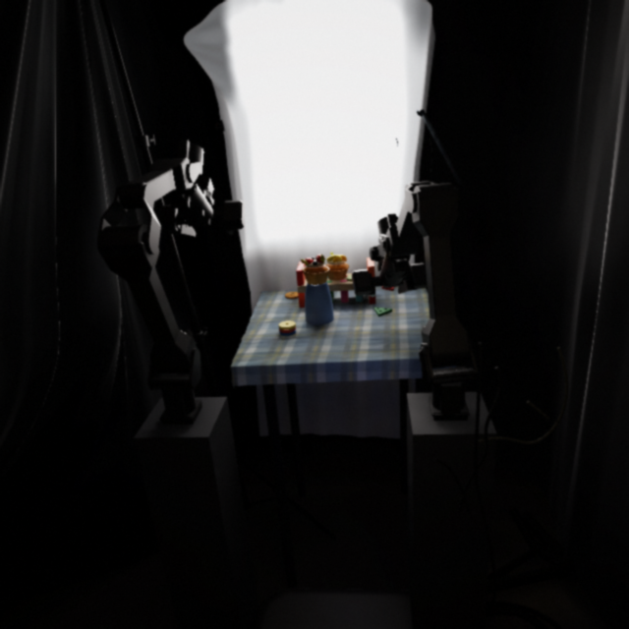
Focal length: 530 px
Pick the nearer of the surface at (452, 221) and the surface at (592, 433).
Answer:
the surface at (452, 221)
Estimate, in the real 3D scene, the distance from the surface at (485, 585) to the surface at (592, 433). Answer in meters. Round it.
Answer:
0.5 m
Which is at less depth: the strawberry cupcake seen at (313, 269) or the surface at (155, 562)?
Answer:
the strawberry cupcake seen at (313, 269)
What is the true 3D distance from the surface at (155, 562) to the strawberry cupcake seen at (313, 269), in meters? Round it.
Answer:
1.1 m
So how far away from us is the surface at (612, 229) in this picture, in meters? Round it.
Answer:
1.2 m
In this picture, how far from the camera is the surface at (485, 585), in meters? Round it.
Answer:
1.0 m
